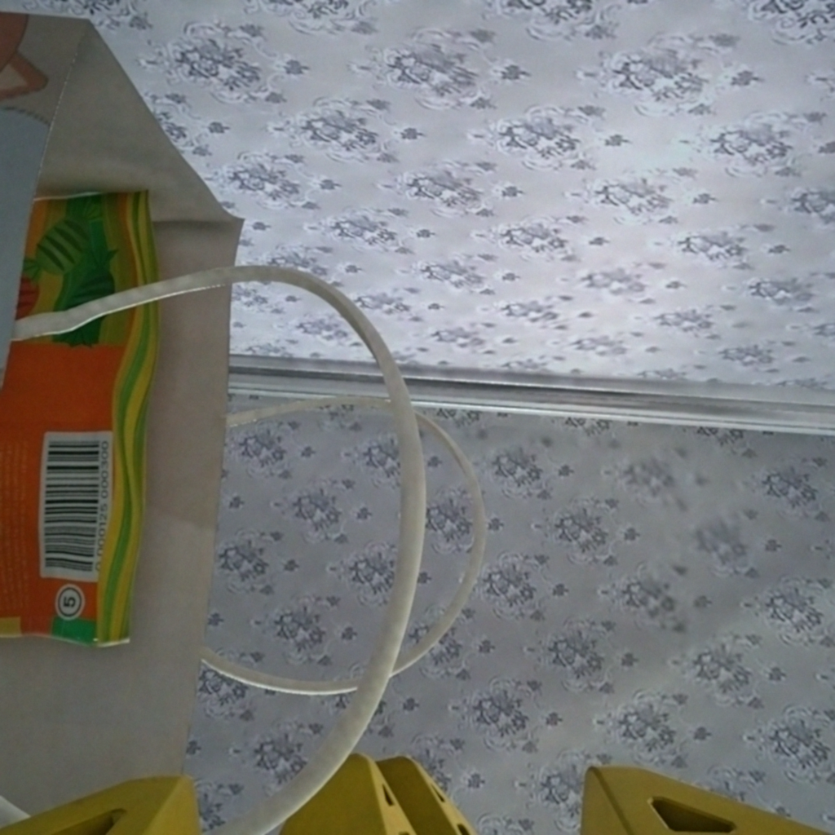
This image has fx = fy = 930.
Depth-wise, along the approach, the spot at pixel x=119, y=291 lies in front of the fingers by 7.6 inches.
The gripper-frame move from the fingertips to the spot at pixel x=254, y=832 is 0.8 inches left, 1.3 inches down and 1.1 inches forward.
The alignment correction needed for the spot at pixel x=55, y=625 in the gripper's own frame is 3.6 inches left and 3.1 inches down.
